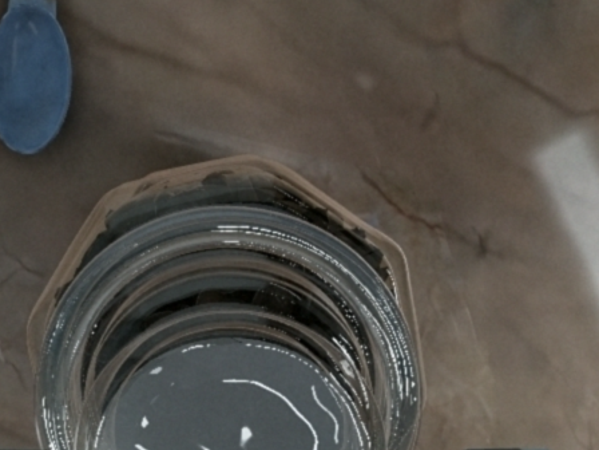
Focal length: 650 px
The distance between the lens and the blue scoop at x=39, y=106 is 27.1cm.
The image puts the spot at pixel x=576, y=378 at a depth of 31.9cm.
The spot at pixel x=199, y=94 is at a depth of 28.2cm.
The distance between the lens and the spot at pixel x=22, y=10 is 25.8cm.
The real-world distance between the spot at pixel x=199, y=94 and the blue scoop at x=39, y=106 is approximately 6.9cm.
